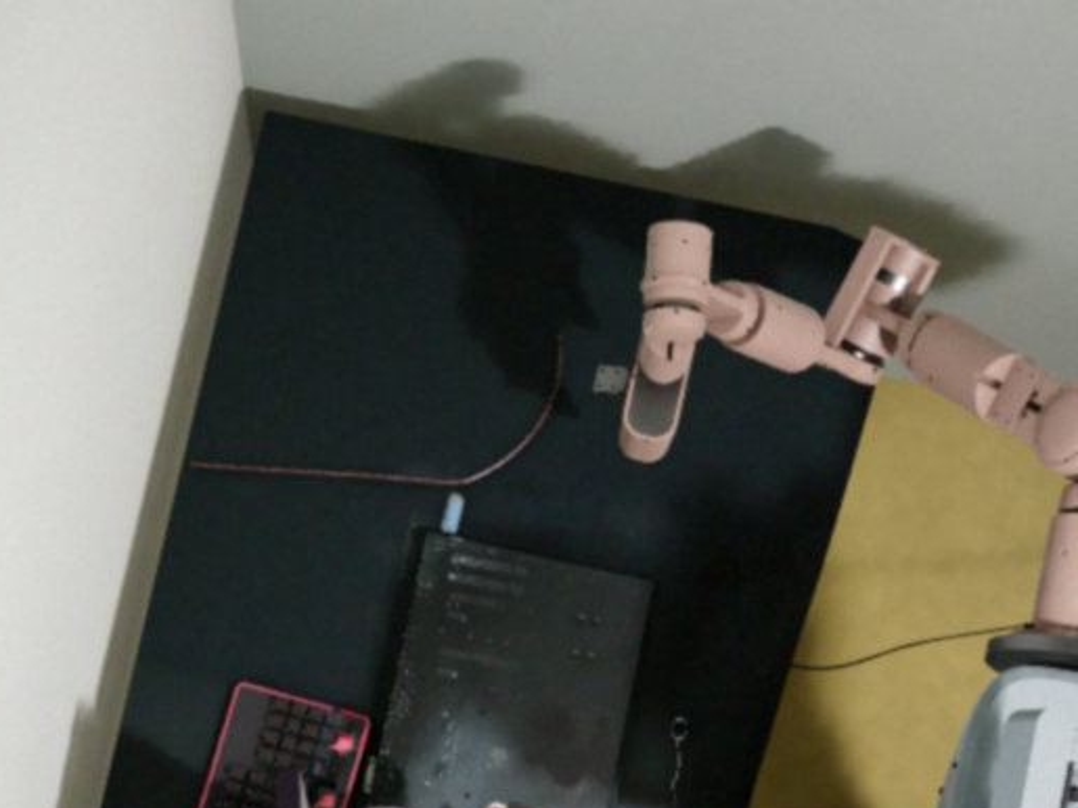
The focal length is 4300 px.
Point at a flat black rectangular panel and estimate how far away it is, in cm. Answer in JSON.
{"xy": [472, 685], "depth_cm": 445.5}
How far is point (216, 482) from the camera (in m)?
4.533
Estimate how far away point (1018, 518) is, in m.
5.263
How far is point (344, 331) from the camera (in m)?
4.566
